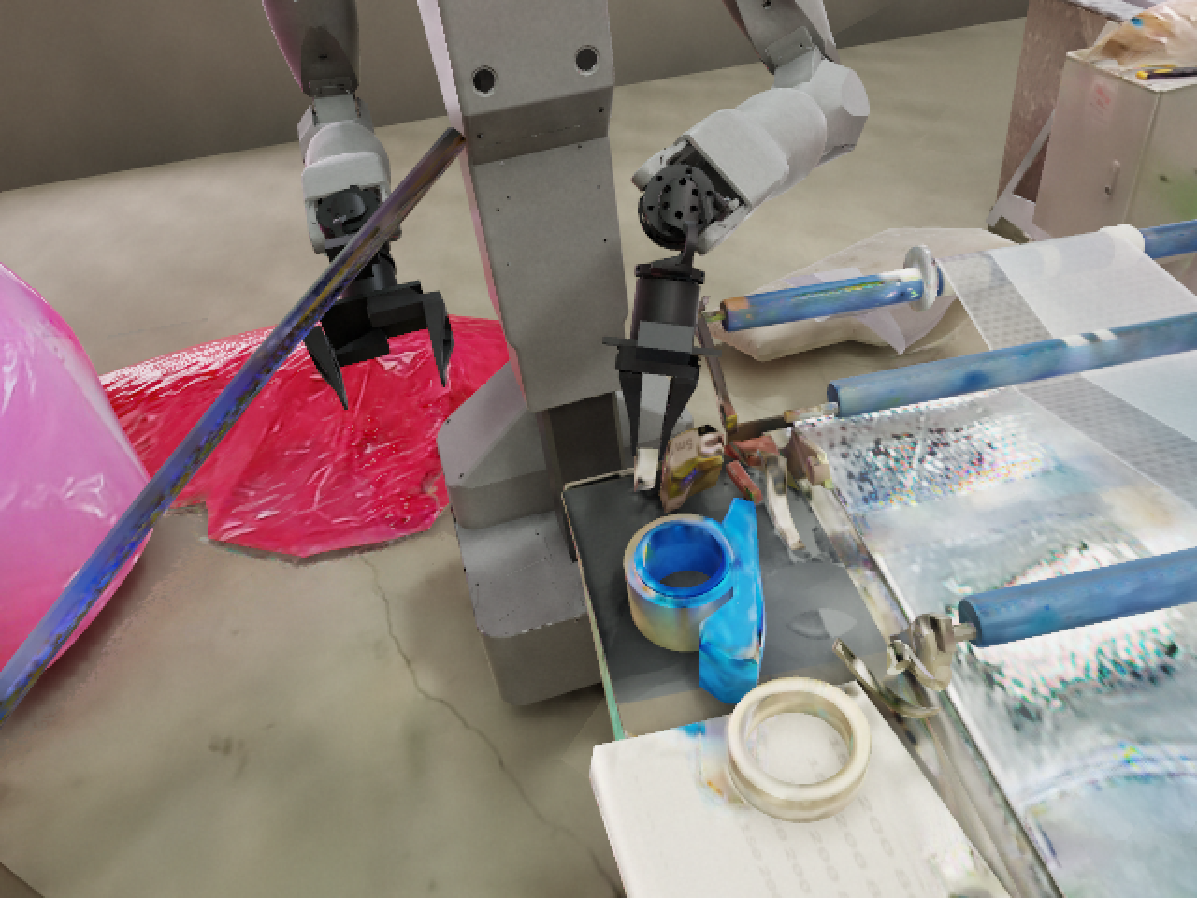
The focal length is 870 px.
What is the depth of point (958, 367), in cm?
81.2
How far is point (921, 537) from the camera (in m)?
0.770
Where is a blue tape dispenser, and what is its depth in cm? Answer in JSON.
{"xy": [691, 618], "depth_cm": 69.4}
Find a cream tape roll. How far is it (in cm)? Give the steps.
Location: (855, 739)
Endpoints: (799, 677), (799, 822)
Apparent span = 822 - 677 = 145 px
True span ≈ 10.2 cm
Depth = focal length * true span / apparent span = 870 * 10.2 / 145 = 61.2 cm
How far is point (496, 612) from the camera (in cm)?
148.3
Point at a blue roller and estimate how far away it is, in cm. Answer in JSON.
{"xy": [919, 388], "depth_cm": 80.8}
